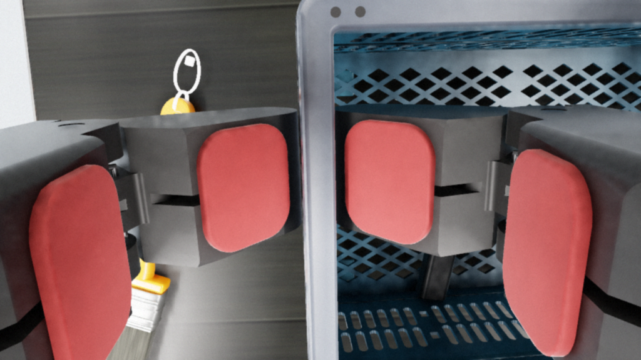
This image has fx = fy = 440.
How far is it from the black bar at (x=435, y=278) over to the point at (x=431, y=314)? The black bar at (x=435, y=278) and the point at (x=431, y=314) are 2.4 cm apart.
Which is closer to where the photo was taken from, the dark blue crate at (x=419, y=28) or the point at (x=398, y=277)? Checking the dark blue crate at (x=419, y=28) against the point at (x=398, y=277), the one with less depth is the dark blue crate at (x=419, y=28).
What distance is the point at (x=431, y=314) from the camera at? The depth of the point at (x=431, y=314) is 28.7 cm.
how far between the point at (x=398, y=277) and the dark blue crate at (x=419, y=28) Between the point at (x=398, y=277) and the dark blue crate at (x=419, y=28), the distance is 22.0 cm.
between the point at (x=2, y=59) and the black bar at (x=435, y=278) which is further from camera Comparing the point at (x=2, y=59) with the black bar at (x=435, y=278), the object at greater depth is the point at (x=2, y=59).
